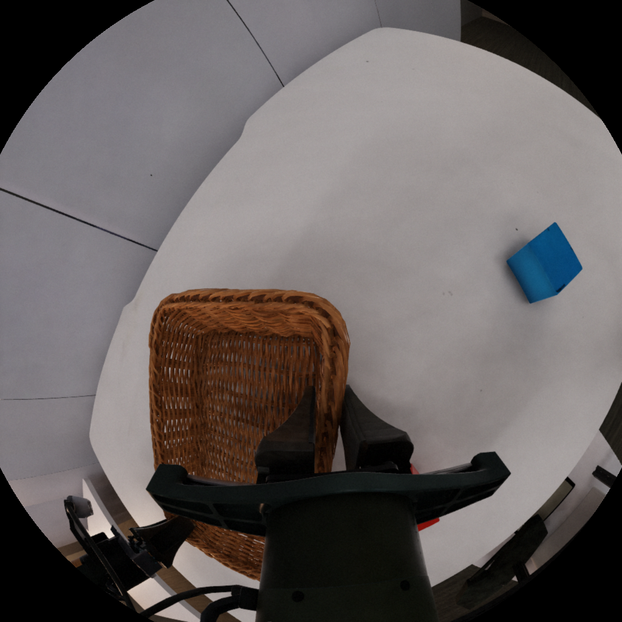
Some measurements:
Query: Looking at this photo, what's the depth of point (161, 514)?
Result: 29.1 centimetres
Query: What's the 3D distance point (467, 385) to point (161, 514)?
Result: 57.2 centimetres
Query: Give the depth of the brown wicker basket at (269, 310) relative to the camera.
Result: 16.5 centimetres
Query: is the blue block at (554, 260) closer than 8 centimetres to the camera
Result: No
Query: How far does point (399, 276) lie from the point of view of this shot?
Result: 21.6 centimetres
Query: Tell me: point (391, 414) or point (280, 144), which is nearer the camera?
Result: Point (391, 414)
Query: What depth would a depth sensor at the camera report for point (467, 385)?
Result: 18.2 centimetres
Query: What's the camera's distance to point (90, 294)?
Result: 29.1 centimetres
